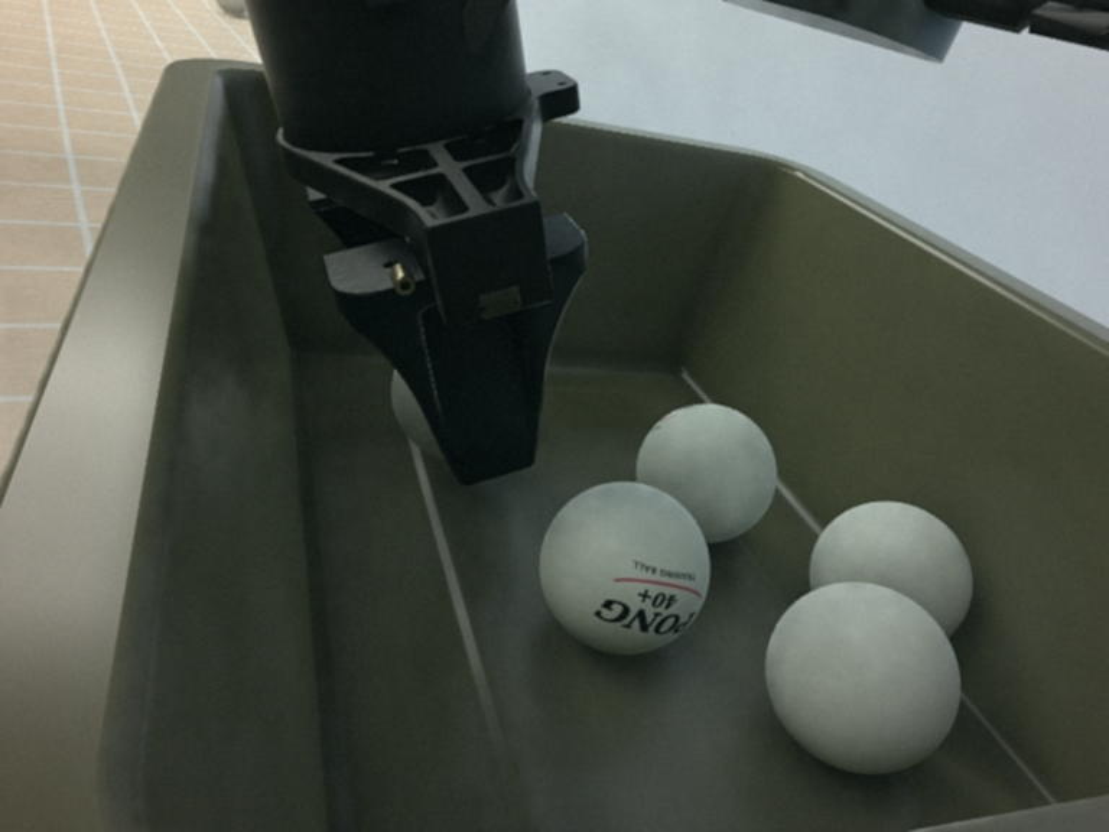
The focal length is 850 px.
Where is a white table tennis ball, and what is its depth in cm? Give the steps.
Position in the image: (643, 556)
Edges: (624, 482), (624, 654)
Apparent size = 654 - 482 = 172 px
Real size ≈ 3.8 cm
Distance = focal length * real size / apparent size = 850 * 3.8 / 172 = 18.8 cm
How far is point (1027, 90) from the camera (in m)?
0.416
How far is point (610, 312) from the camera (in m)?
0.342
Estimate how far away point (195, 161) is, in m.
0.180
